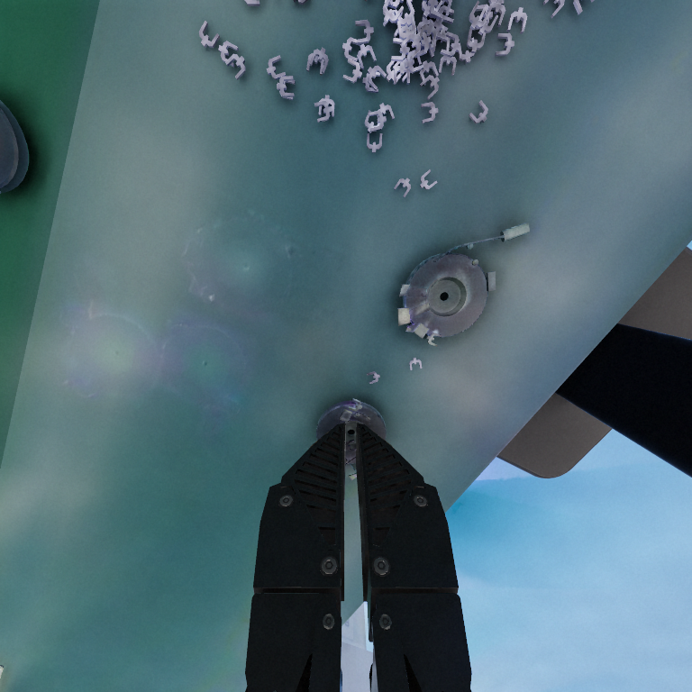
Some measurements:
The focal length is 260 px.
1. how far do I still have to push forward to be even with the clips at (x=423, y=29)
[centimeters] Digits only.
1.4
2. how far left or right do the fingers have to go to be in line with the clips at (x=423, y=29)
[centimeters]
2.7 right
